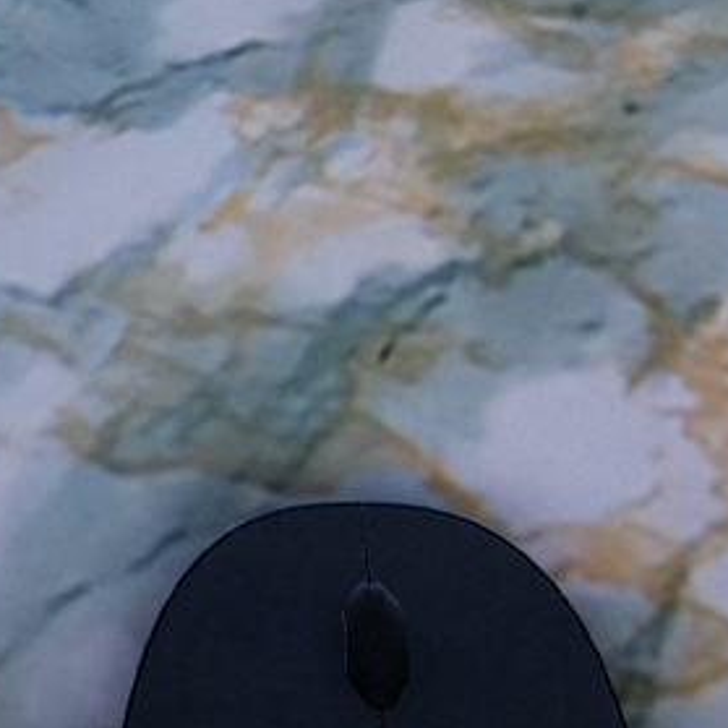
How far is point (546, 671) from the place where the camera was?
0.332ft

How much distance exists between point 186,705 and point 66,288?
2.90 inches

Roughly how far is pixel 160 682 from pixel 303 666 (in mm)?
15

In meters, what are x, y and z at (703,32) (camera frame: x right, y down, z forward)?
(0.056, -0.055, 0.183)

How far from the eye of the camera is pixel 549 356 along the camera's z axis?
0.149 metres

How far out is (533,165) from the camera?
0.166 meters

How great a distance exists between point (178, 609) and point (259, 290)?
0.192 feet

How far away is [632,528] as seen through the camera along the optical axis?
0.448 feet

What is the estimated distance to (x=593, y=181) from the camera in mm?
165

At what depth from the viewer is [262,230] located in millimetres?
156

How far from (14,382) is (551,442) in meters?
0.075

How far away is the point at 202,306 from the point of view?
149 mm

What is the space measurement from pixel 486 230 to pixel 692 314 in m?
0.032

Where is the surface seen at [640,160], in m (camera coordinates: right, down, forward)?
(0.042, -0.031, 0.168)

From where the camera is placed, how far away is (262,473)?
0.136 m

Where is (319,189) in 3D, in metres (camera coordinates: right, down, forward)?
(-0.007, -0.027, 0.161)

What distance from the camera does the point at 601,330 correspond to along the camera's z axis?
0.152 meters
